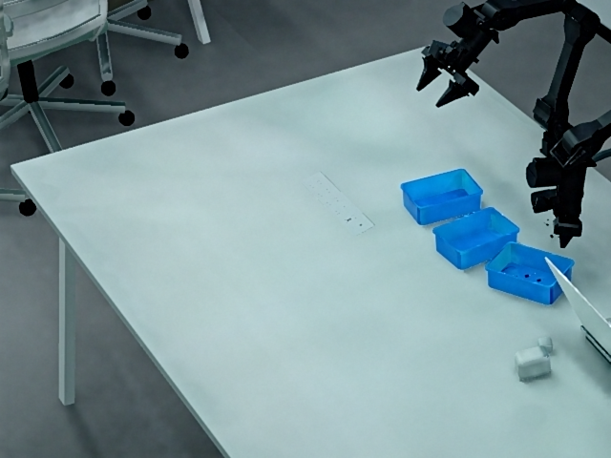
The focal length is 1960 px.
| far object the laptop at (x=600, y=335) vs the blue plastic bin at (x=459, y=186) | blue plastic bin |
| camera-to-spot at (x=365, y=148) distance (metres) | 4.94 |
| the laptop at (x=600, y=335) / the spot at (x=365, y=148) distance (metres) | 1.08 |
